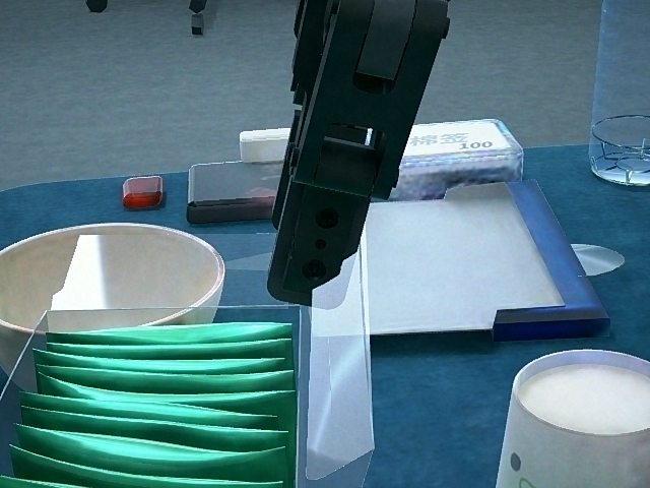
The spot at pixel <439, 471> is at a depth of 618 millimeters.
The spot at pixel <169, 425> is at a depth of 496 millimeters.
The spot at pixel <163, 363> is at a depth of 534 millimeters.
The spot at pixel <38, 375> is at a depth of 545 millimeters.
The spot at pixel <344, 161> is at a depth of 359 millimeters.
The spot at pixel <329, 51> is at a depth of 332 millimeters.
